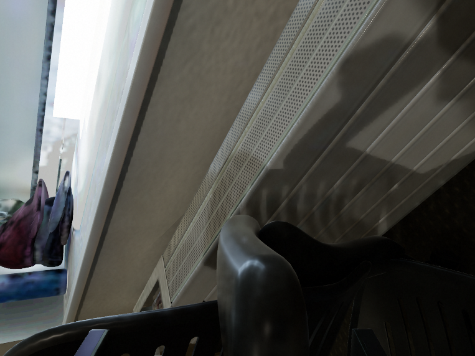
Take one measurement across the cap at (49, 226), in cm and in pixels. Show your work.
Real size: about 22.4 cm
Edge pixels: (40, 264), (61, 179)
Apparent size = sqrt((61 - 40)^2 + (264 - 179)^2) = 88 px
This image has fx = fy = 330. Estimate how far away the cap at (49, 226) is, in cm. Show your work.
Depth = focal length * real size / apparent size = 330 * 22.4 / 88 = 84.0 cm
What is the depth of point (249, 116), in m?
0.478
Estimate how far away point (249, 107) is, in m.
0.478
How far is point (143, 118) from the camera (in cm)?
46.7
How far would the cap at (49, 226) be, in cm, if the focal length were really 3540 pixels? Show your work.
Depth = focal length * real size / apparent size = 3540 * 22.4 / 88 = 901.1 cm
